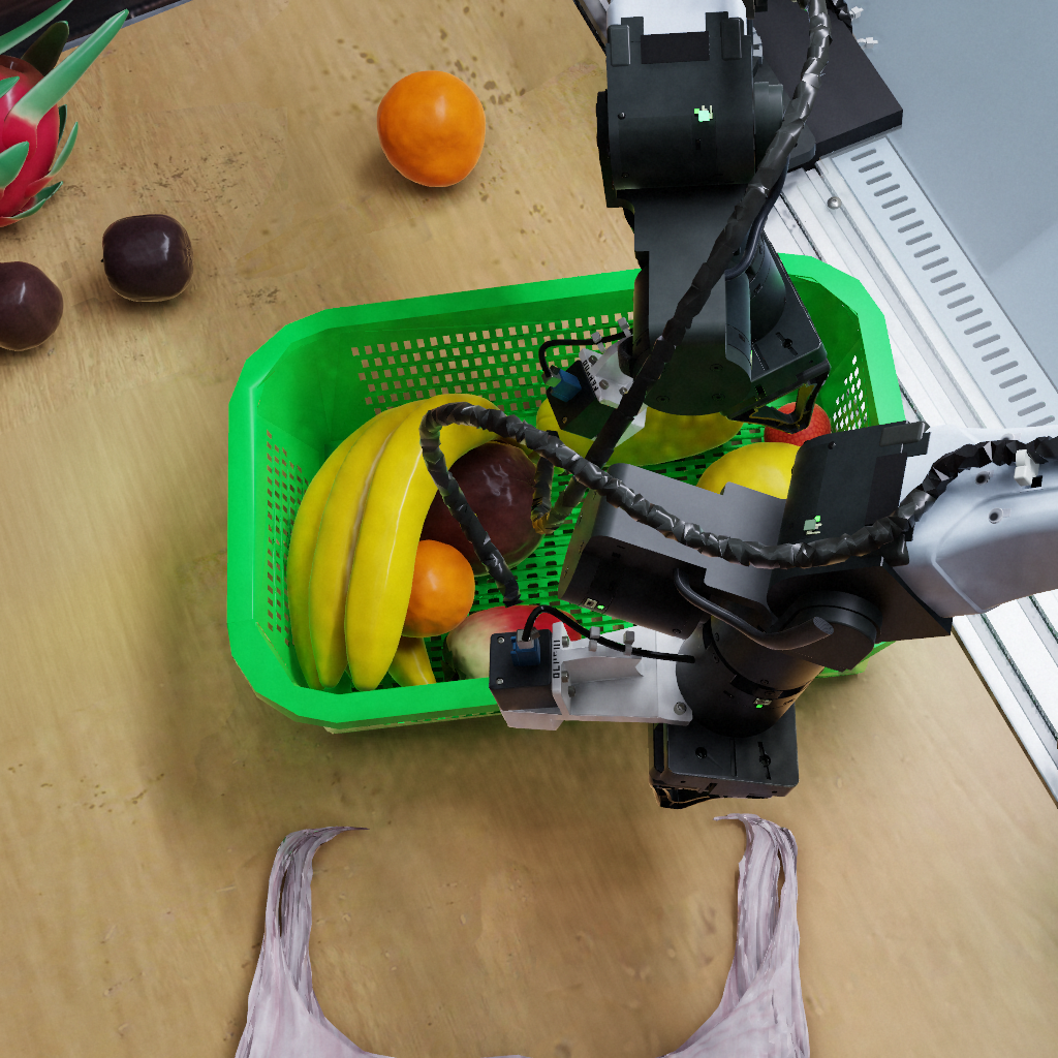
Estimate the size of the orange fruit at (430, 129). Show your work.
True size ≈ 7.5 cm
Opposite edges: (430, 70), (430, 187)
Apparent size = 187 - 70 = 117 px
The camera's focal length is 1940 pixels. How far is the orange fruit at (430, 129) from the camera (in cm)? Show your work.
Depth = focal length × true size / apparent size = 1940 × 7.5 / 117 = 124.4 cm
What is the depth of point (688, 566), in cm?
80.4
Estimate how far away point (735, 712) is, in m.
0.88
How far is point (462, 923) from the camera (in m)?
1.05
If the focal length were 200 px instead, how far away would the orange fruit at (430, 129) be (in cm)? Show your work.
Depth = focal length × true size / apparent size = 200 × 7.5 / 117 = 12.8 cm
